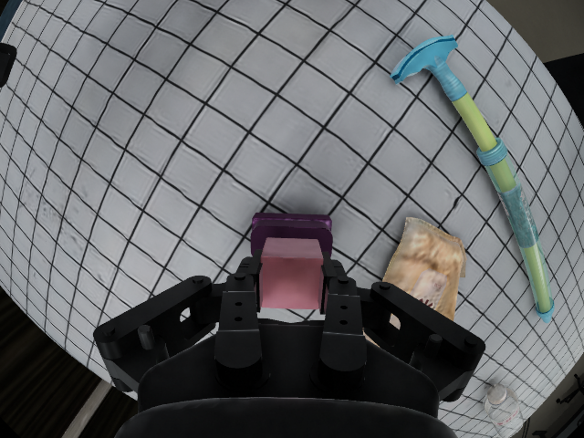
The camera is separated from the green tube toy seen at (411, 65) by 17.5cm.
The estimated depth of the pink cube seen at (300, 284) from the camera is 14.0cm.
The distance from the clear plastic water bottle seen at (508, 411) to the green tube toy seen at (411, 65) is 49.7cm.
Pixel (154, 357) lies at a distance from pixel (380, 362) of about 7.0cm.
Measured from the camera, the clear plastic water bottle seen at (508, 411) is 24.0cm away.
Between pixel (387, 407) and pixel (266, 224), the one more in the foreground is pixel (387, 407).
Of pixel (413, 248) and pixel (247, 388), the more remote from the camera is pixel (413, 248).
